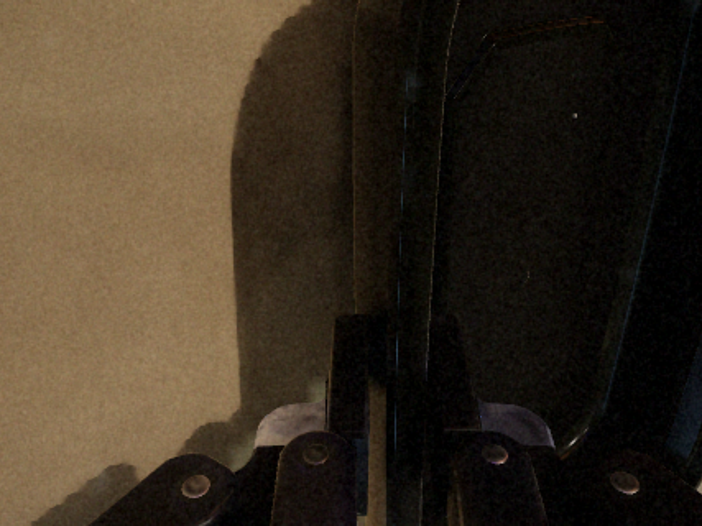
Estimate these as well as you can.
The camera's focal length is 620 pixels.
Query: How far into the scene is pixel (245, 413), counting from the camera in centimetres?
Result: 14.7 cm
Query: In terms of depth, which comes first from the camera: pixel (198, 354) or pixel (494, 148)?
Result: pixel (198, 354)
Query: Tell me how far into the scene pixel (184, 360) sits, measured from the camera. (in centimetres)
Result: 12.4 cm
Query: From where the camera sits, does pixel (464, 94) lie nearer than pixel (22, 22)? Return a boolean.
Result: false
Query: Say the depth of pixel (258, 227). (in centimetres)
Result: 12.6 cm
